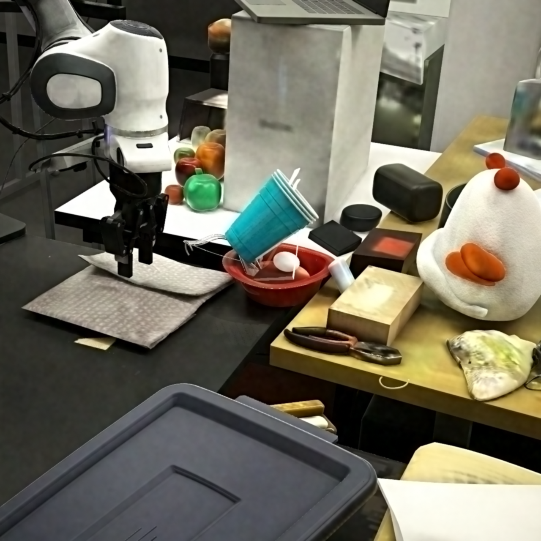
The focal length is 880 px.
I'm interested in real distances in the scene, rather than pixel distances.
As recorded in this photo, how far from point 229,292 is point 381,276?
235 mm

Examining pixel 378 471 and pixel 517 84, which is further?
pixel 517 84

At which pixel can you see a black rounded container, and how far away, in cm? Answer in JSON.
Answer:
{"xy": [418, 200], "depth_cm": 153.8}

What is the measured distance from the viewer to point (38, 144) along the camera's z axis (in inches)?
106.90

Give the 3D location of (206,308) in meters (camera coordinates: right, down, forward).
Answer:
(-0.094, 0.056, 1.292)

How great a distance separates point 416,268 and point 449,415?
9.80 inches

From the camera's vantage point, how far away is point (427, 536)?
59.2 centimetres

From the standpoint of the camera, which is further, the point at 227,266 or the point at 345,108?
the point at 345,108

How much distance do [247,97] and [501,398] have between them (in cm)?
89.6

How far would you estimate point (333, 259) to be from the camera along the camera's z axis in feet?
4.442

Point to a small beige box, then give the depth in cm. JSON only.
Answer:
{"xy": [392, 296], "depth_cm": 121.1}

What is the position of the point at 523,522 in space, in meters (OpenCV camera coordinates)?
(0.177, 0.177, 0.614)

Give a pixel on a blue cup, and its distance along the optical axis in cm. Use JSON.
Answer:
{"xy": [283, 219], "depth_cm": 127.2}

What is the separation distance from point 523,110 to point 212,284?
35.44 inches

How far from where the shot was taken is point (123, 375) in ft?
3.672

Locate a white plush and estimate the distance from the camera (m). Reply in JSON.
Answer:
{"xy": [490, 261], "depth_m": 1.142}

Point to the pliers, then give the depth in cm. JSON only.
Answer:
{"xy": [301, 334], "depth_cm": 118.0}

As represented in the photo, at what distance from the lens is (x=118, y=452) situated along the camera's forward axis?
2.616 feet

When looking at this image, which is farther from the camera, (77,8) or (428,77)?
(428,77)

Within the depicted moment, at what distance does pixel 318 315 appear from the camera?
48.83 inches

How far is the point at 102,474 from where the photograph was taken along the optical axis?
775 mm

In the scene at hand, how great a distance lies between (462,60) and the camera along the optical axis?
87.48 inches
